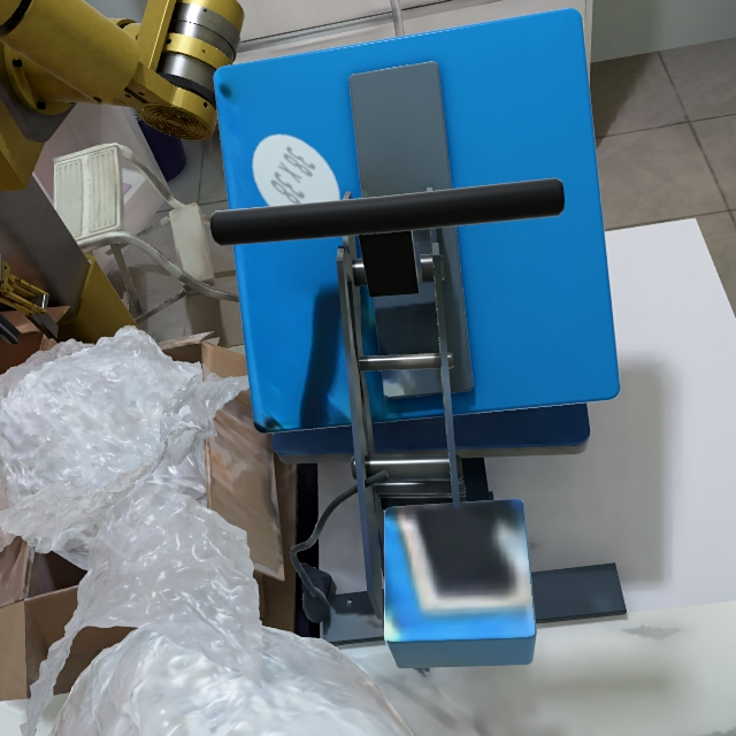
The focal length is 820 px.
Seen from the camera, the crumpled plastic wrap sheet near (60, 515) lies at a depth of 86.2 cm.
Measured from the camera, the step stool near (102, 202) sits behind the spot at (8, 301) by 74.2 cm.
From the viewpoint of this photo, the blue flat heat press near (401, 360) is 80.1 cm away.
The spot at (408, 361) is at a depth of 80.0 cm.
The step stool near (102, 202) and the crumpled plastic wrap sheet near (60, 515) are 116.0 cm apart.
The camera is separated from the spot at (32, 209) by 131.3 cm.
